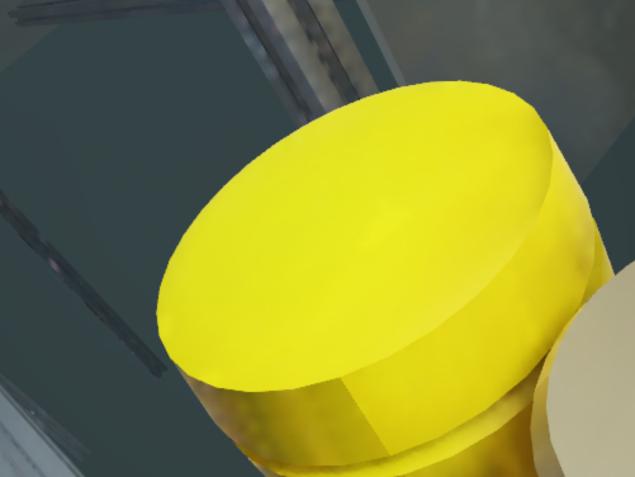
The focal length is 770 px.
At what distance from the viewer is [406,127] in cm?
14.3

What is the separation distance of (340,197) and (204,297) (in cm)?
3.0

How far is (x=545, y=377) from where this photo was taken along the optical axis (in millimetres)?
103

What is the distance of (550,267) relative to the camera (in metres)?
0.12

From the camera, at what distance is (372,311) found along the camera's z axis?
0.11 metres

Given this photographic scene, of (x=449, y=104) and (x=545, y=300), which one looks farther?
(x=449, y=104)

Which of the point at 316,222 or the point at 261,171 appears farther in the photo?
the point at 261,171

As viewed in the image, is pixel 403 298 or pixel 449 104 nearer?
pixel 403 298

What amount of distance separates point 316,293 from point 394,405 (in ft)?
0.07

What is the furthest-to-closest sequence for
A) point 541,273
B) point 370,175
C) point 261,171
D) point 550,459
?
1. point 261,171
2. point 370,175
3. point 541,273
4. point 550,459

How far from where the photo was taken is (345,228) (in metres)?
0.13

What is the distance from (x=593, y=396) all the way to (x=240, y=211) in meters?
0.08

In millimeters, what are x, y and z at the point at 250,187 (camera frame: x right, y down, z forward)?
(-14, -10, 155)

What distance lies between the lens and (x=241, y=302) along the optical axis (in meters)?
0.13

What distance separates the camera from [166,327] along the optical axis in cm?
13.9

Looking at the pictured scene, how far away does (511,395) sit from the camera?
120mm

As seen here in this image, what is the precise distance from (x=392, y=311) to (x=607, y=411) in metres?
0.03

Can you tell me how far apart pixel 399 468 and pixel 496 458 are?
0.051 ft

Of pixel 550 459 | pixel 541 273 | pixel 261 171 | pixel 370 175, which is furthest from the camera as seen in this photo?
pixel 261 171

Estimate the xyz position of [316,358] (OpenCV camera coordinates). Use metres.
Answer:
(0.000, 0.018, 0.113)

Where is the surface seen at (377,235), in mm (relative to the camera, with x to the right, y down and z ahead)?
(10, -1, 123)

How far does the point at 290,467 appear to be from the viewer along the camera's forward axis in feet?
0.43

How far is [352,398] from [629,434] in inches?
1.51
